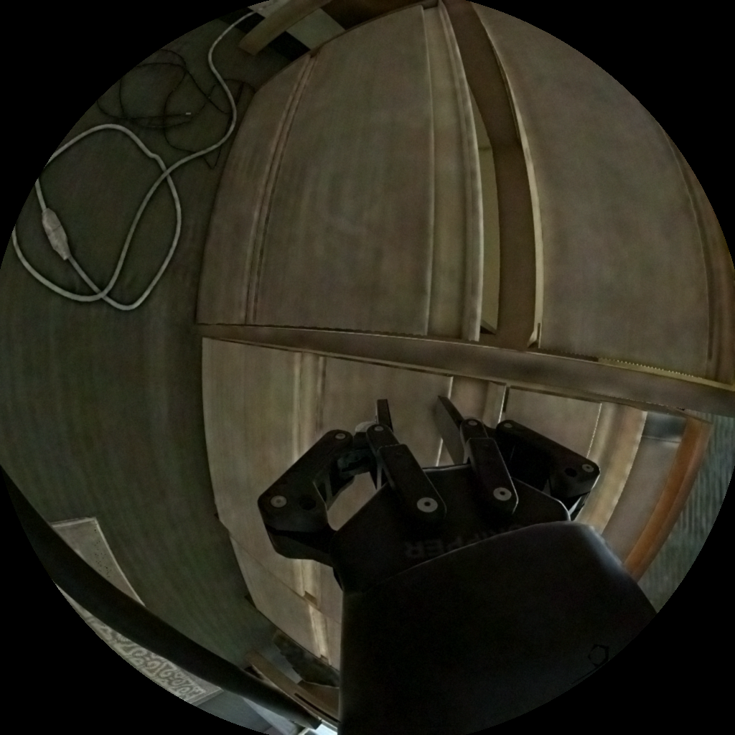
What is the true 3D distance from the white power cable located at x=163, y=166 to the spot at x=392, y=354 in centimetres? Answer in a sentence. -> The 3D distance between the white power cable located at x=163, y=166 and the spot at x=392, y=354 comes to 53.5 centimeters.
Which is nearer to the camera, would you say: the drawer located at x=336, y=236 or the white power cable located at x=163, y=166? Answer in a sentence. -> Of the drawer located at x=336, y=236 and the white power cable located at x=163, y=166, the camera is closer to the drawer.
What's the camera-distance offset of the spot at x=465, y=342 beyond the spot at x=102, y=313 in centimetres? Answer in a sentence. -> Along the viewing axis, the spot at x=465, y=342 lies beyond the spot at x=102, y=313 by 36.9 centimeters.
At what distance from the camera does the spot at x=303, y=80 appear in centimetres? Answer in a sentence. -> The spot at x=303, y=80 is at a depth of 27.1 centimeters.
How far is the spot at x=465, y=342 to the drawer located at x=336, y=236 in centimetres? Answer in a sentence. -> A string stretched from the spot at x=465, y=342 to the drawer located at x=336, y=236 would measure 49.7 centimeters.
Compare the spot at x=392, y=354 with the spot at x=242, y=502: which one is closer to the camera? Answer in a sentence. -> Depth-wise, of the spot at x=392, y=354 and the spot at x=242, y=502, the nearer is the spot at x=392, y=354.
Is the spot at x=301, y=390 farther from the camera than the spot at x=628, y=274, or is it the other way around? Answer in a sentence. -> Out of the spot at x=301, y=390 and the spot at x=628, y=274, the one further from the camera is the spot at x=301, y=390.
